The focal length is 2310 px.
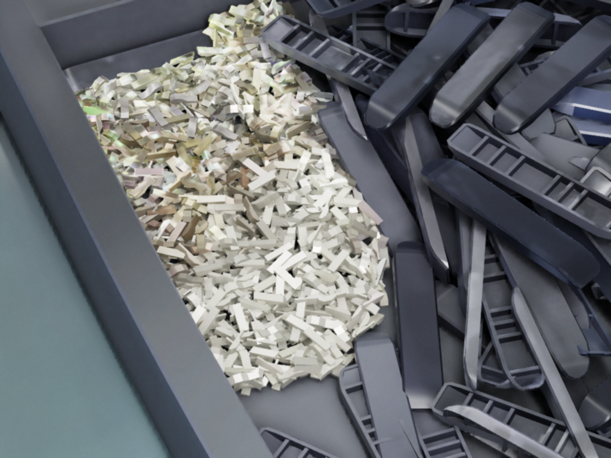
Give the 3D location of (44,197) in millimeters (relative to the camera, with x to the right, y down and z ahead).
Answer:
(-78, -9, 692)

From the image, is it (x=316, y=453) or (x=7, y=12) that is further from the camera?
(x=7, y=12)

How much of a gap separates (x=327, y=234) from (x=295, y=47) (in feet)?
0.229

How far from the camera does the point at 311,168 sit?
686 mm

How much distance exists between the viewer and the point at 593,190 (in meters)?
0.644

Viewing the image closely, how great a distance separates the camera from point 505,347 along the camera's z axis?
62.9cm

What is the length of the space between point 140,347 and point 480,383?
94 millimetres

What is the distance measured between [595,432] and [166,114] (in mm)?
167

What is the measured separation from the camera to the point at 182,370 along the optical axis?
0.612 meters

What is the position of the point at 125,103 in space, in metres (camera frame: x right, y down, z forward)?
(-0.055, -0.038, 0.702)

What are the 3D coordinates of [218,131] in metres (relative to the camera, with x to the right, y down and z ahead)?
(-0.026, -0.029, 0.693)

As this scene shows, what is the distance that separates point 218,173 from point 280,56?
54 mm

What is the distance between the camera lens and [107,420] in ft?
2.101

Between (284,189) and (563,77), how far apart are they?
3.45 inches

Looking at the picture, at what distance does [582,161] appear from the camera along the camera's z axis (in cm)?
65.7

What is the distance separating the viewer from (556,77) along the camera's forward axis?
0.674 m

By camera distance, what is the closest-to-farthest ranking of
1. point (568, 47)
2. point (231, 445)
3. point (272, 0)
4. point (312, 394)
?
point (231, 445), point (312, 394), point (568, 47), point (272, 0)

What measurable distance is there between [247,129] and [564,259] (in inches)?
4.74

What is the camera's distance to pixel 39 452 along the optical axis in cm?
63.2

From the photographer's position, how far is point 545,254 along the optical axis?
24.72 inches

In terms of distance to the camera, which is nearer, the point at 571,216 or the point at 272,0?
the point at 571,216

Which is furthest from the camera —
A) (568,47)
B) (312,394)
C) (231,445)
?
(568,47)

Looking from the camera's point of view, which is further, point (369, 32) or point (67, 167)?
point (369, 32)
